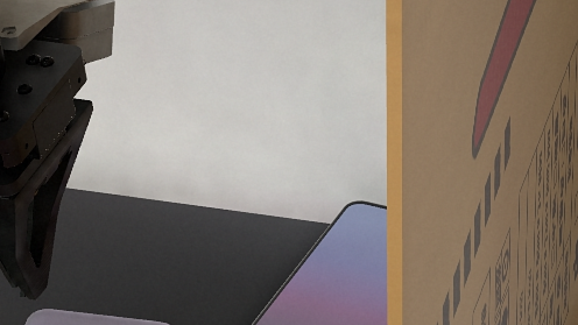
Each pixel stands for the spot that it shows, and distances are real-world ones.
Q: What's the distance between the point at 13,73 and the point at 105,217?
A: 1 ft
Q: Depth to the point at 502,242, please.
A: 4 ft
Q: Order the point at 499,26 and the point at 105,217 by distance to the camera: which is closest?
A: the point at 499,26
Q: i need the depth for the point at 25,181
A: 4 ft
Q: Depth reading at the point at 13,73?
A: 4 ft
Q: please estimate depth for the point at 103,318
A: 5 ft
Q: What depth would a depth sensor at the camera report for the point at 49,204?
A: 4 ft
